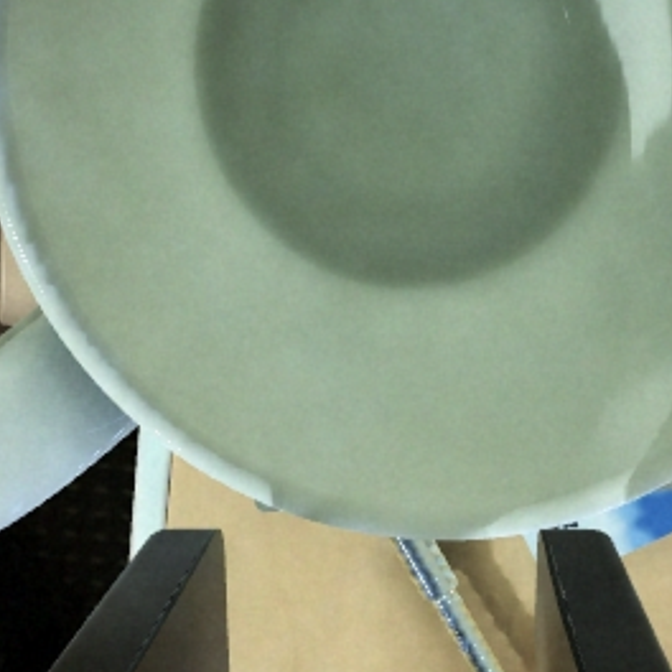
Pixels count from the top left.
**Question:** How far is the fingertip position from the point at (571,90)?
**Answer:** 12.2 cm

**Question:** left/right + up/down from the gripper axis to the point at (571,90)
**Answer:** right by 3.1 cm, then up by 5.9 cm

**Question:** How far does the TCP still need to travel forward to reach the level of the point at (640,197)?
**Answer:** 7.3 cm

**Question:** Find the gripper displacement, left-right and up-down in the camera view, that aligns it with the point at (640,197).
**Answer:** right by 3.8 cm, then up by 4.0 cm

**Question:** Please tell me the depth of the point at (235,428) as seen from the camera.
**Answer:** 11.6 cm

